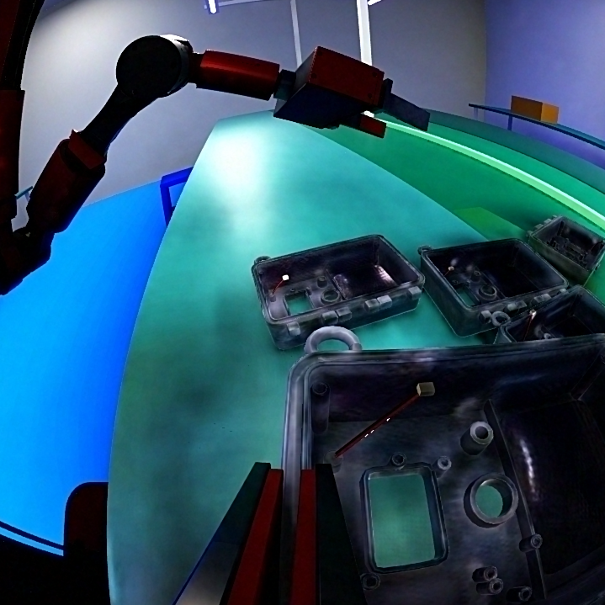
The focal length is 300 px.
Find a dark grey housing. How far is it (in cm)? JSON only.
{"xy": [361, 279], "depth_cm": 30.3}
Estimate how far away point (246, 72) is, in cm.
25.2
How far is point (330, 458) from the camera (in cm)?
8.5
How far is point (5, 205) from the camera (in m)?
0.204
